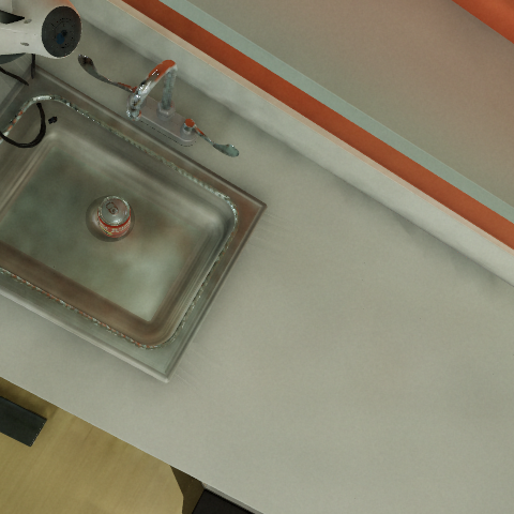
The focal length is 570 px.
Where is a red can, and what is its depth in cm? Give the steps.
Pixel: (108, 209)
Edges: (98, 216), (130, 216)
Size in pixels = 130 - 98 = 32 px
Physical size ≈ 5.4 cm
Depth = focal length × physical size / size in pixels = 570 × 5.4 / 32 = 96.2 cm
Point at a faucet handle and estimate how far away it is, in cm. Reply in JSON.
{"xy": [88, 63], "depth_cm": 93.0}
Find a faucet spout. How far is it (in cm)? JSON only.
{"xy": [166, 100], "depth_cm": 95.2}
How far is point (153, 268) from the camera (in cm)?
110.7
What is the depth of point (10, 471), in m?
1.661
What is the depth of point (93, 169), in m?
1.109
